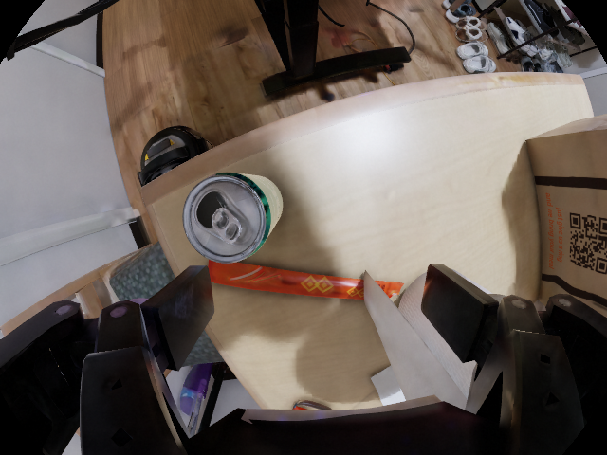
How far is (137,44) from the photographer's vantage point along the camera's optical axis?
816mm

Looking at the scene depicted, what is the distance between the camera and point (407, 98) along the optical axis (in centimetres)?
21.5

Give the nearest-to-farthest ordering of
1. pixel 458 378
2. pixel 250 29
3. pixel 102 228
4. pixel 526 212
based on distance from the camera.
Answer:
pixel 458 378 < pixel 526 212 < pixel 102 228 < pixel 250 29

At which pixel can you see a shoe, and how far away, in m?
(501,45), 0.752 m

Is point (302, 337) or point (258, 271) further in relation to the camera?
point (302, 337)

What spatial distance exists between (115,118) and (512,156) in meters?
1.546

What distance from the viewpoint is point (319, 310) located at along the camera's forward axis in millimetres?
261

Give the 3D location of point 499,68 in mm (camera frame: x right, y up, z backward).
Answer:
(1165, 945, -837)

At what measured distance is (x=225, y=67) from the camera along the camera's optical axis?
0.875 meters

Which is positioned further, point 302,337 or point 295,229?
point 302,337

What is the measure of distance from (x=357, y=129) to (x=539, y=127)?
31.6 centimetres

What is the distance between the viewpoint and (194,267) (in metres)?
0.081

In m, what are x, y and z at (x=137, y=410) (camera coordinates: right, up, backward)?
(-0.019, -0.020, -0.016)

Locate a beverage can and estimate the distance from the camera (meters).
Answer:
(212, 206), 0.190 meters

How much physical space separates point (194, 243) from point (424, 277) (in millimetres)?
236

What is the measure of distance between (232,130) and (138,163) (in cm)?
52.3

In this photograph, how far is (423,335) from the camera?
0.625 ft

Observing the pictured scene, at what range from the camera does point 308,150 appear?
0.747 feet

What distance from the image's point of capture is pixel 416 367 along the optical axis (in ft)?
0.394
